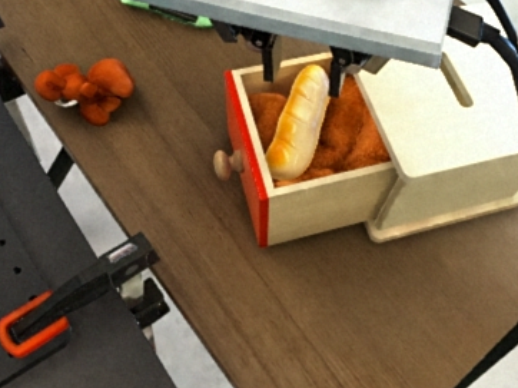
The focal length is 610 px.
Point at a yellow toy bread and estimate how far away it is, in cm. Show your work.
Position in the image: (309, 88)
Endpoints: (280, 116), (318, 131)
Size in the image = √((318 - 280)² + (131 - 116)²) = 41 px
Real size ≈ 3.1 cm
Distance from the camera = focal length · real size / size in the image = 610 · 3.1 / 41 = 46.1 cm
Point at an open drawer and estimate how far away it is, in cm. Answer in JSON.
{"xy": [302, 208], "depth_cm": 45.0}
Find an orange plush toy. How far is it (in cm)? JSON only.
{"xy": [96, 83], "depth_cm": 51.2}
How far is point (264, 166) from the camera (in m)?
0.431
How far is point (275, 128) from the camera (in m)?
0.478
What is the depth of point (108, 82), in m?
0.509
